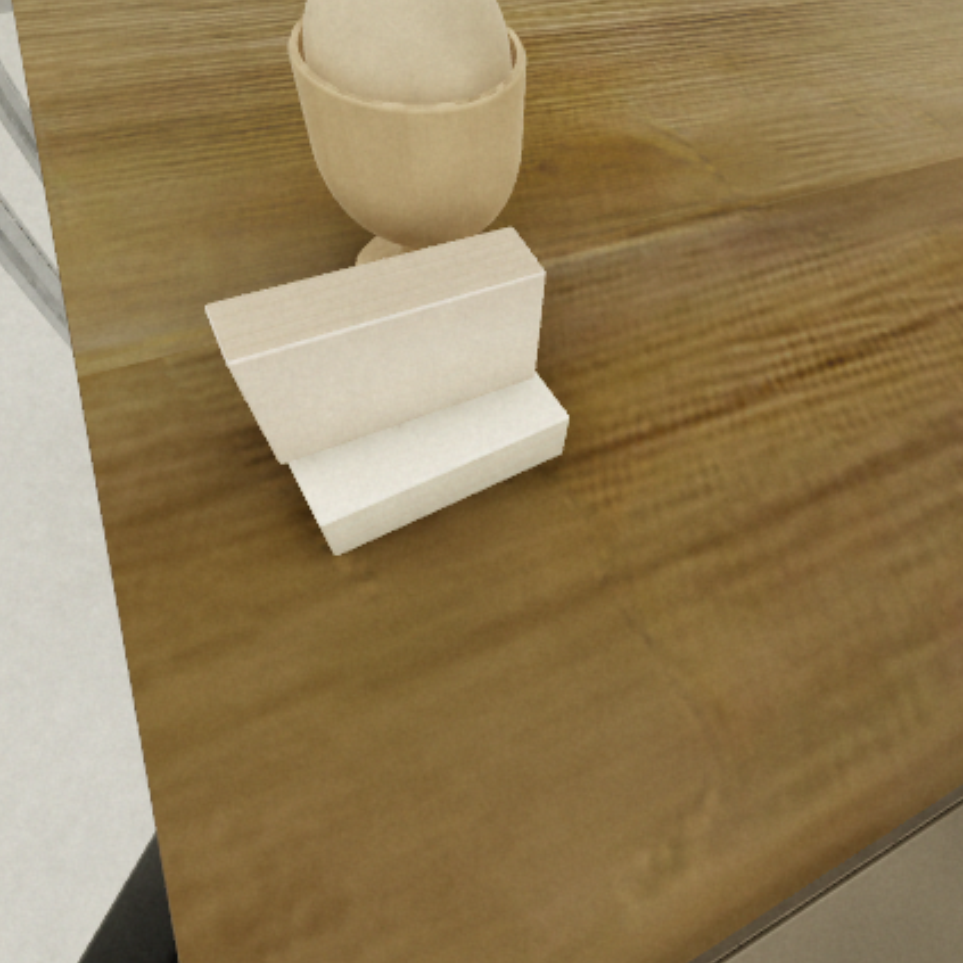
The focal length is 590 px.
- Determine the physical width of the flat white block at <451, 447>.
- roughly 20 mm
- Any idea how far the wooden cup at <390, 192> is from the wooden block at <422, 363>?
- roughly 39 mm
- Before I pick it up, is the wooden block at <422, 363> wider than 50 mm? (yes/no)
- no
